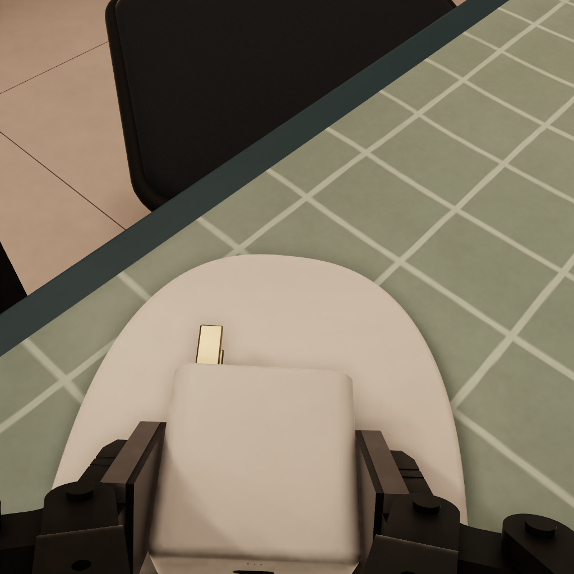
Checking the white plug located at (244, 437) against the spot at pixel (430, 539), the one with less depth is the spot at pixel (430, 539).
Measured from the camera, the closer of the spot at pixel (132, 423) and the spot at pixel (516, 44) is the spot at pixel (132, 423).
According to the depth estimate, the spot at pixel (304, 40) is 81.0 cm from the camera.
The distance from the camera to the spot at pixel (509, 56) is 31.7 cm.
